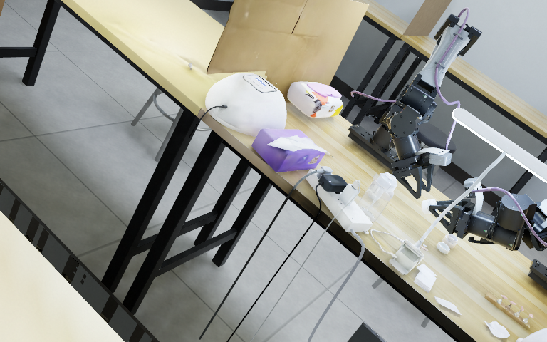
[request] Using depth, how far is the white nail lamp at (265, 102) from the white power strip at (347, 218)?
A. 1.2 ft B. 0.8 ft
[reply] A
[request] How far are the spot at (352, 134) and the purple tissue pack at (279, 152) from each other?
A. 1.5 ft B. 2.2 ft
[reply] A
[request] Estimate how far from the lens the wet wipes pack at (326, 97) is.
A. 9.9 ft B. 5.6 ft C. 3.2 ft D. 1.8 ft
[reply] B
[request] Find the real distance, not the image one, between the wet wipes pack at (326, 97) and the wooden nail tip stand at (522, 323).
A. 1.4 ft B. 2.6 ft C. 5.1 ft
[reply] B
